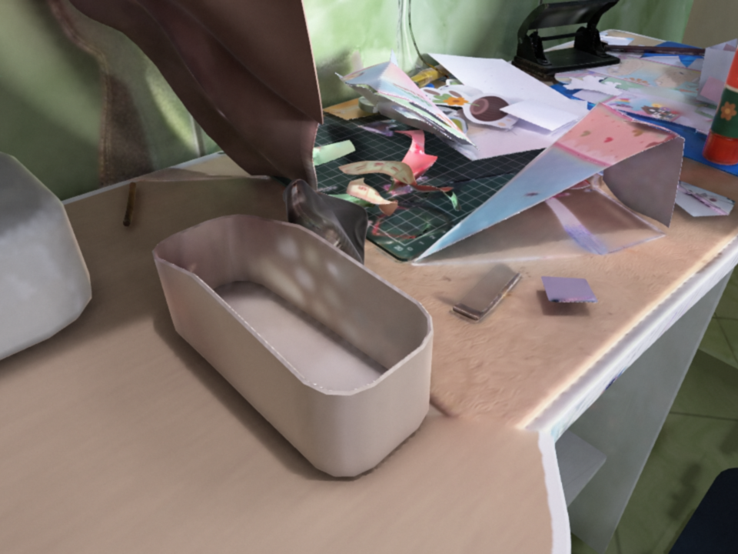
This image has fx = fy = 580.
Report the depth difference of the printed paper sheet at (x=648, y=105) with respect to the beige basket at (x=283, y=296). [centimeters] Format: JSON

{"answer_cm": 22.8}

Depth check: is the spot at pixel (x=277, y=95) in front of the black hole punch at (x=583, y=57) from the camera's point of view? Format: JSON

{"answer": true}

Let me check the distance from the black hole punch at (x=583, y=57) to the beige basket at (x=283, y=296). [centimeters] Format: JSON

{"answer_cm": 51.9}

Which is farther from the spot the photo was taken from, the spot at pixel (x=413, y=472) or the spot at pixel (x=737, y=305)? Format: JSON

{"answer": "spot at pixel (x=737, y=305)"}

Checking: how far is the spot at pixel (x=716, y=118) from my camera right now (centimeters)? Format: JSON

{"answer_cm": 44.7}

